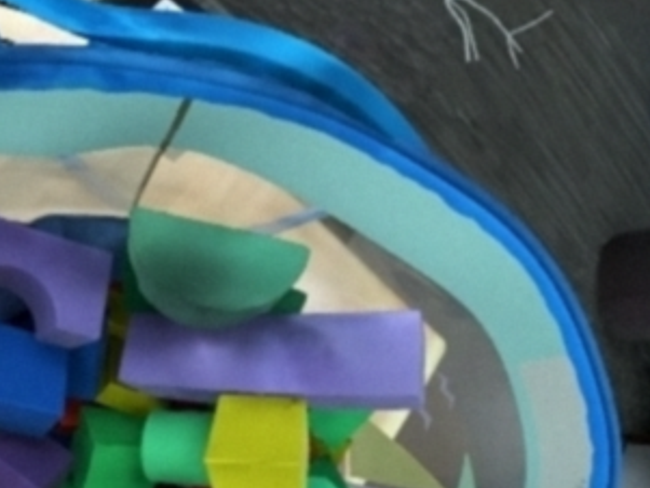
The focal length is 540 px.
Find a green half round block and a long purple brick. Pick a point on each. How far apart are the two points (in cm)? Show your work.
Green half round block: at (219, 266), depth ≈ 21.0 cm
Long purple brick: at (363, 368), depth ≈ 19.5 cm
Offset across the image ≈ 6.7 cm
Depth offset = 21.0 - 19.5 = 1.5 cm
Total distance = √(offset across the image² + depth offset²) = √(6.7² + 1.5²) = 6.9 cm
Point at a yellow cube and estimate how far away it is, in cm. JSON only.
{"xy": [247, 456], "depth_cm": 18.1}
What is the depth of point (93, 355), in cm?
23.2
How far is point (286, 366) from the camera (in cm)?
20.6
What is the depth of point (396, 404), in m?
0.20
